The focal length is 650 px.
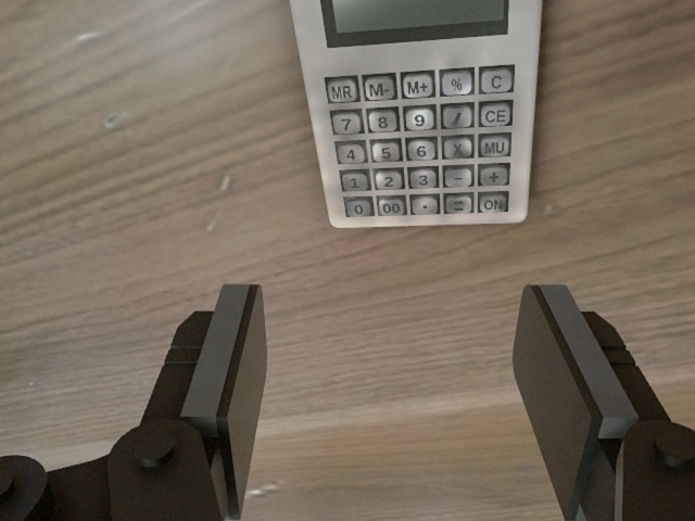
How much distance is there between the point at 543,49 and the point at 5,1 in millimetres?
132

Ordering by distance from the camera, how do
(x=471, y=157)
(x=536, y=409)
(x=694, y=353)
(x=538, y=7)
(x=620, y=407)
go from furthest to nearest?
(x=694, y=353) > (x=471, y=157) > (x=538, y=7) > (x=536, y=409) > (x=620, y=407)

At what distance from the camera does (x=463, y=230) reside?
0.194m

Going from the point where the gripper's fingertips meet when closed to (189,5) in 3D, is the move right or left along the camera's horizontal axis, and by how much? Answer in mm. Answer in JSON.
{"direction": "left", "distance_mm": 47}

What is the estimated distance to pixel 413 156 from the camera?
168 millimetres

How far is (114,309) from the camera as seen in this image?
9.29 inches

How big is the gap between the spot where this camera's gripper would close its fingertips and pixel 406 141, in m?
0.061

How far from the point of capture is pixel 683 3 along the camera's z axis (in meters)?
0.145

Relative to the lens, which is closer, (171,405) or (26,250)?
(171,405)

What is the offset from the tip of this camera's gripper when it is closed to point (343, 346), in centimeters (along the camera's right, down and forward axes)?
(-1.0, 1.7, 11.1)

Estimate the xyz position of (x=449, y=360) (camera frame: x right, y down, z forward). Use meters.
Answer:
(0.037, 0.036, 0.235)

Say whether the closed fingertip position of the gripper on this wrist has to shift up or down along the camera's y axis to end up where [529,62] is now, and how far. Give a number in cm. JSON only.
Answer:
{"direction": "up", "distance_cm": 5.9}

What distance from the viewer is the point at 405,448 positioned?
276 millimetres

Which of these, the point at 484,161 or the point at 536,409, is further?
the point at 484,161

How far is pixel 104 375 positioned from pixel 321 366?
9.1 cm

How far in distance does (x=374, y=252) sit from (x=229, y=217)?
4.6 cm

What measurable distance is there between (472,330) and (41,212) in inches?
5.76

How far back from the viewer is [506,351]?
22.8 cm

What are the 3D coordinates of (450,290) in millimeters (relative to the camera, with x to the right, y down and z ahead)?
(33, 10, 211)

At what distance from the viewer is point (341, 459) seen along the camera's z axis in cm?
28.7

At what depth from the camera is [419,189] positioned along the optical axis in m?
0.176

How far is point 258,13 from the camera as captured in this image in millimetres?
157

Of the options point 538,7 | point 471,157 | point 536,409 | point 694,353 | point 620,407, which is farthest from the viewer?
point 694,353

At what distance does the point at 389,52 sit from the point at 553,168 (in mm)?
58

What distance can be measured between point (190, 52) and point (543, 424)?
0.399ft

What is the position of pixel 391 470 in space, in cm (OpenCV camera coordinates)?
(1.9, 9.3, 28.9)

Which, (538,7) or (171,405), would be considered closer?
(171,405)
